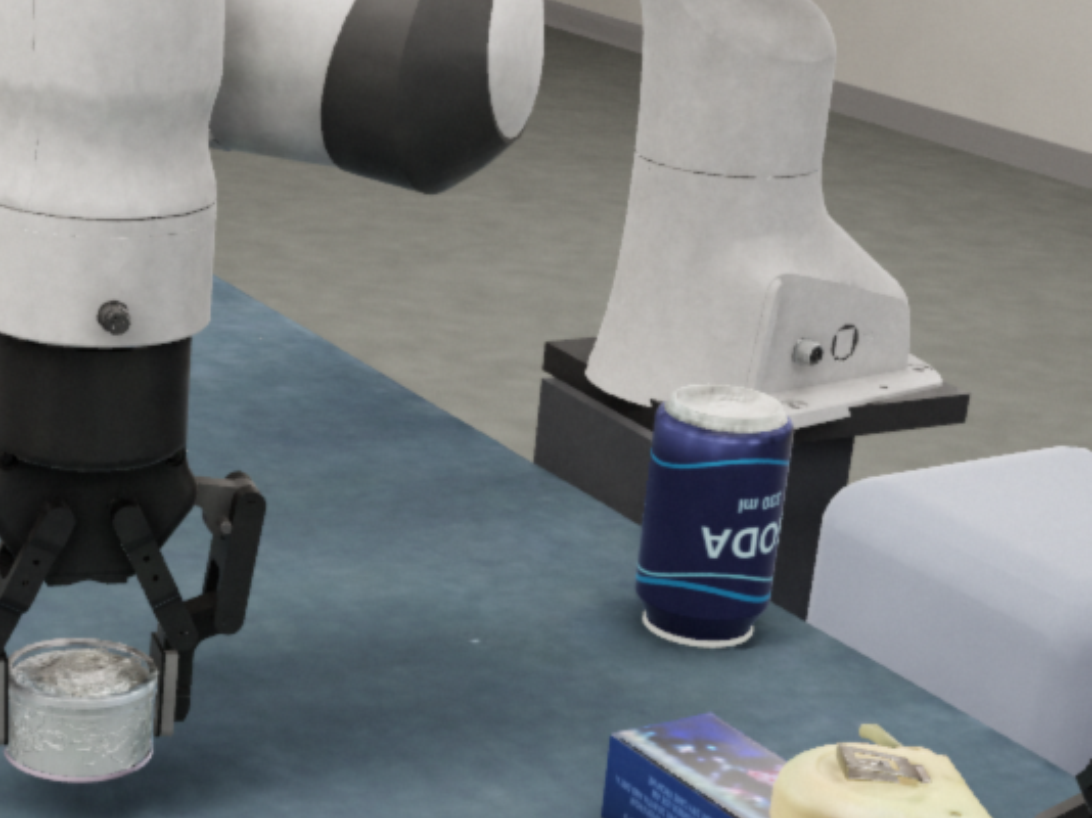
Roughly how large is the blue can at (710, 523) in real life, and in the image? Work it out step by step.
Actual span ≈ 12.5 cm
Edges: (695, 645), (729, 384)
Span in the image = sqrt((729 - 695)^2 + (645 - 384)^2) = 263 px
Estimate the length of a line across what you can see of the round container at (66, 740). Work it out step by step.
Actual span ≈ 5.6 cm
Edges: (8, 741), (153, 739)
Span in the image = sqrt((153 - 8)^2 + (741 - 739)^2) = 145 px
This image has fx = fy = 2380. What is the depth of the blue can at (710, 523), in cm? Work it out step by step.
Depth = focal length * actual span / span in the image = 2380 * 12.5 / 263 = 113.1 cm
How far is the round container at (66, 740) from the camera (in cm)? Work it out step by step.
Depth = focal length * actual span / span in the image = 2380 * 5.6 / 145 = 91.9 cm
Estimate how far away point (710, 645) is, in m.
1.123
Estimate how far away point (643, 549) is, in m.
1.126
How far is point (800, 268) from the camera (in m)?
1.396
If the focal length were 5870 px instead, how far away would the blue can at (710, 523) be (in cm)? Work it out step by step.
Depth = focal length * actual span / span in the image = 5870 * 12.5 / 263 = 279.0 cm
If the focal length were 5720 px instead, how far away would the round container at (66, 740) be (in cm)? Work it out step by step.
Depth = focal length * actual span / span in the image = 5720 * 5.6 / 145 = 220.9 cm
